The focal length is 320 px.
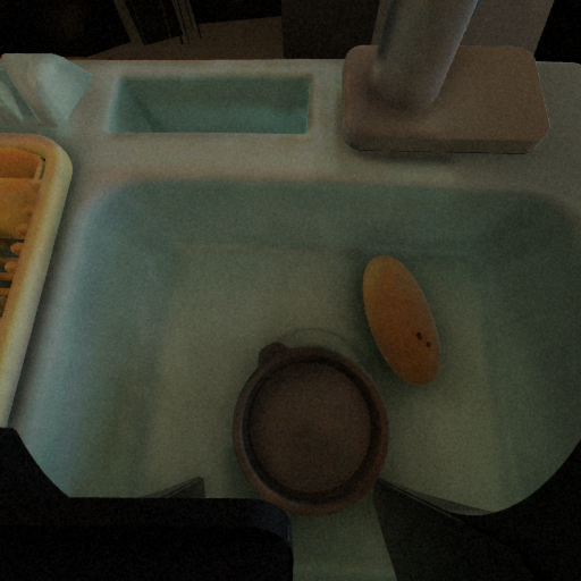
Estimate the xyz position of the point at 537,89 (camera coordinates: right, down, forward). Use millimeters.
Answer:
(107, -87, 140)

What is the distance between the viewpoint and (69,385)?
13.1cm

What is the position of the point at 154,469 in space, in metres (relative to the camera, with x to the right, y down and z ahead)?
(-0.068, 0.089, 0.161)

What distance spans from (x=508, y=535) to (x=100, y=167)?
0.181m

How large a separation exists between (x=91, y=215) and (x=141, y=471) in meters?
0.125

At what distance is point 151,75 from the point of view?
0.517ft

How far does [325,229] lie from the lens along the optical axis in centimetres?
17.1

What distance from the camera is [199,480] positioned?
0.434 feet

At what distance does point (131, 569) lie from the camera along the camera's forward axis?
3.0 centimetres

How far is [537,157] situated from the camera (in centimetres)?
13.9

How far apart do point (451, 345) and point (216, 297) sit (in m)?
0.132

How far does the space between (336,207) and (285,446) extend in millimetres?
110

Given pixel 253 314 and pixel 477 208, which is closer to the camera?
pixel 477 208

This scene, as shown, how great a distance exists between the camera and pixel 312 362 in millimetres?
149

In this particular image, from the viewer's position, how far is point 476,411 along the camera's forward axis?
0.542ft

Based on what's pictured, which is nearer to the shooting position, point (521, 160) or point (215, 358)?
point (521, 160)

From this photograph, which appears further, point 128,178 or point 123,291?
point 123,291
